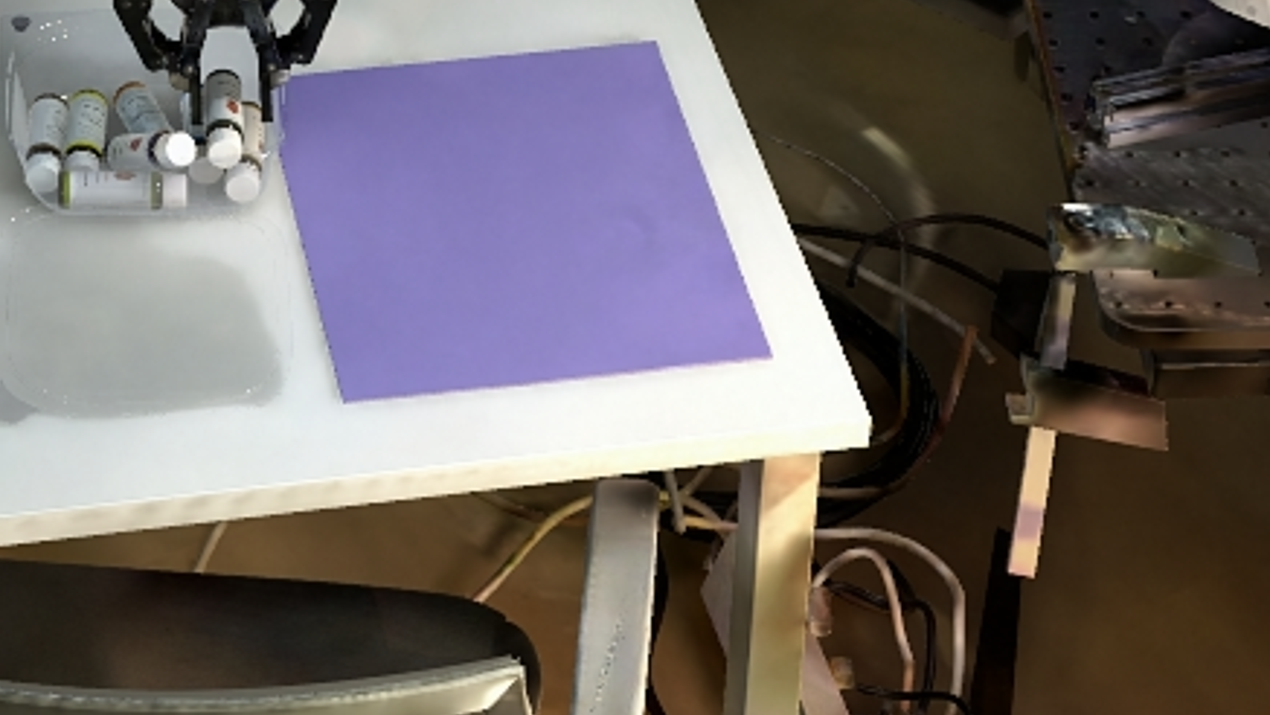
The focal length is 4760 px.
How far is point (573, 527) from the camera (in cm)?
383.1
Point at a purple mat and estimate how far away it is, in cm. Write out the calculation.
Location: (419, 202)
Opposite edges: (302, 241), (714, 198)
Apparent size = sqrt((714 - 302)**2 + (241 - 198)**2) = 414 px
Real size ~ 25.8 cm
Distance = focal length * real size / apparent size = 4760 * 25.8 / 414 = 296.6 cm
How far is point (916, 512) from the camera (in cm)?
385.3
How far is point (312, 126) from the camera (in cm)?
299.4
